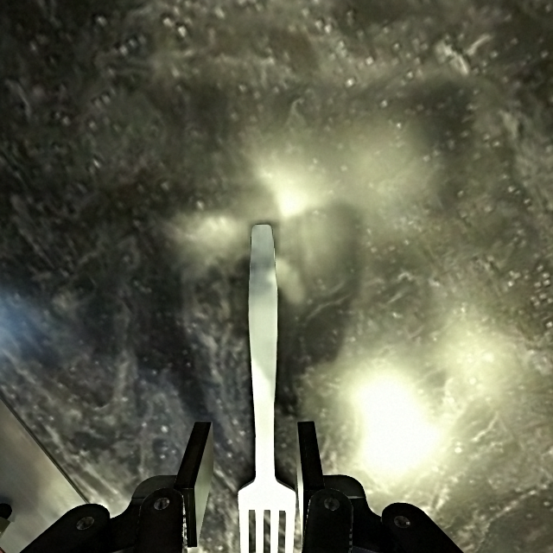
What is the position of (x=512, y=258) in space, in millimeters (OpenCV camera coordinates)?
(89, -7, 152)

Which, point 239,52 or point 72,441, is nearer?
point 239,52

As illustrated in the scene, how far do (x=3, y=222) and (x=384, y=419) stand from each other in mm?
172

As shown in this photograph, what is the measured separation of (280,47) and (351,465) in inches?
6.65

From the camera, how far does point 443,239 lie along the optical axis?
15.2 cm

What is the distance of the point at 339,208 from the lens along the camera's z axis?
0.15 meters

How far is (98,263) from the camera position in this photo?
0.16 m

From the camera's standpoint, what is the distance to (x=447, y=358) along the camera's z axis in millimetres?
163

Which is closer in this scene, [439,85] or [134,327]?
[439,85]

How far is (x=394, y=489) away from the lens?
0.590ft

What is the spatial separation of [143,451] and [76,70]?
0.15 m

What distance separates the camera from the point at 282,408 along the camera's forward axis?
0.17 metres

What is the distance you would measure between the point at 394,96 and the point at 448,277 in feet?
0.23

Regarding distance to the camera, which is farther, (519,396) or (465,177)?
(519,396)

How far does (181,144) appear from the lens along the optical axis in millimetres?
146

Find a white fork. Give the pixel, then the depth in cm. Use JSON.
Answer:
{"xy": [258, 308], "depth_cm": 15.6}

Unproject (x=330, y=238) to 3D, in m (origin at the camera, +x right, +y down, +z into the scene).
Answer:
(0.020, -0.015, 0.153)

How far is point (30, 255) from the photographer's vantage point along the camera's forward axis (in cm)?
15.8
